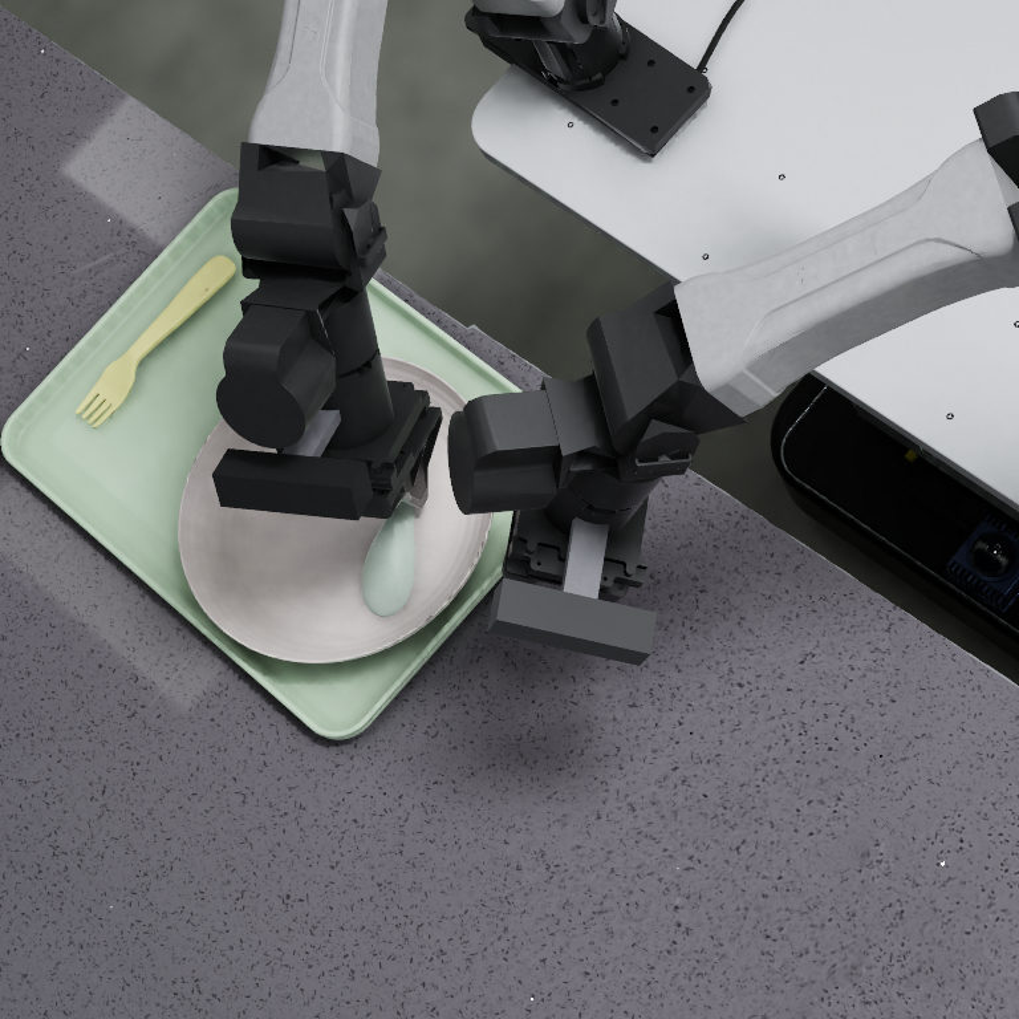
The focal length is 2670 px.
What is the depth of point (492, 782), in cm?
168.4
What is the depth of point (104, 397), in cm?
187.0
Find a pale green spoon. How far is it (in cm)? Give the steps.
Location: (394, 565)
Endpoints: (366, 556), (415, 561)
Size in the image = √((415 - 366)² + (561 - 556)²) = 49 px
Real size ≈ 3.2 cm
Depth = focal length · real size / size in the image = 2670 · 3.2 / 49 = 174.4 cm
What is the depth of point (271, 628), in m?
1.758
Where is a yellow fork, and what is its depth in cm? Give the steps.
Location: (118, 370)
Endpoints: (85, 419), (225, 257)
Size in the image = √((225 - 85)² + (419 - 257)²) = 214 px
Real size ≈ 15.0 cm
Depth = focal length · real size / size in the image = 2670 · 15.0 / 214 = 187.1 cm
